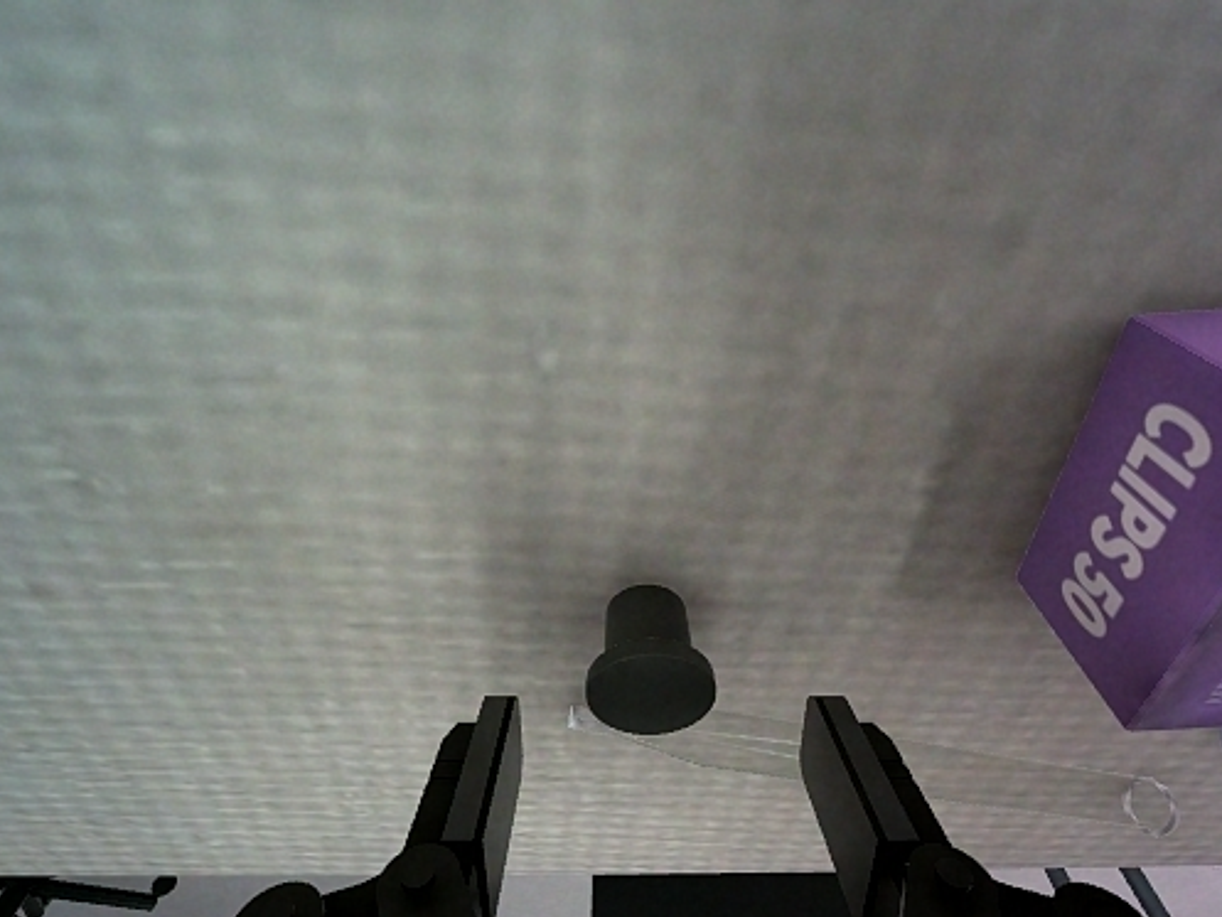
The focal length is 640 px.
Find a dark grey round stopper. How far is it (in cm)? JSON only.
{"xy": [655, 701], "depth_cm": 14.9}
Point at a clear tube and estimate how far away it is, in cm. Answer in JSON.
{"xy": [1129, 797], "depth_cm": 20.7}
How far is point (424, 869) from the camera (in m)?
0.094
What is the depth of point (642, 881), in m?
0.317
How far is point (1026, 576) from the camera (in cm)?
15.8
